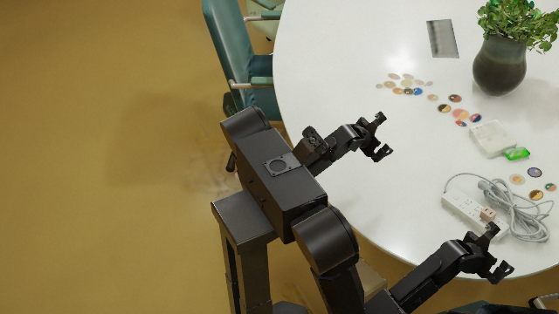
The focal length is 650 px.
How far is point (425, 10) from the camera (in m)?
3.03
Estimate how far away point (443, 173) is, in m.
2.27
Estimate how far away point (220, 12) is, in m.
2.87
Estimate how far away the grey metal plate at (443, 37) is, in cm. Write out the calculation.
True span ≈ 11.8 cm
Opposite edges: (429, 42), (455, 37)
Apparent span = √((455 − 429)² + (42 − 37)²) = 26 px
Distance from the camera = focal length × true span / apparent span = 650 × 11.8 / 26 = 295.0 cm
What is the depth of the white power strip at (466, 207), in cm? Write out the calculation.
True span ≈ 7.5 cm
Opposite edges: (460, 217), (473, 199)
Apparent span = √((473 − 460)² + (217 − 199)²) = 22 px
Distance from the camera = focal length × true span / apparent span = 650 × 7.5 / 22 = 221.6 cm
